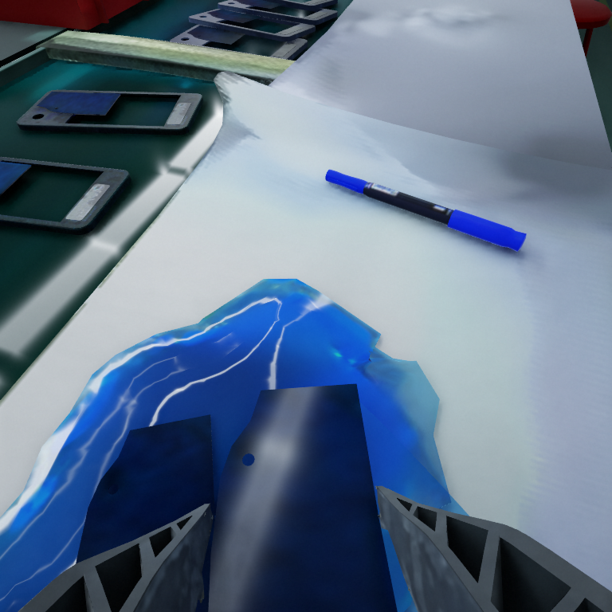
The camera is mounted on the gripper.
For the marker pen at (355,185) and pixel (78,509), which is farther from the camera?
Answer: The marker pen at (355,185).
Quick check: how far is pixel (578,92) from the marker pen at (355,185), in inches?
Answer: About 11.1 inches.
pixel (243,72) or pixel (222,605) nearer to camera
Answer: Pixel (222,605).
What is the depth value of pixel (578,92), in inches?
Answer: About 15.6 inches.
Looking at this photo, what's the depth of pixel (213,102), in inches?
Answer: About 16.9 inches.
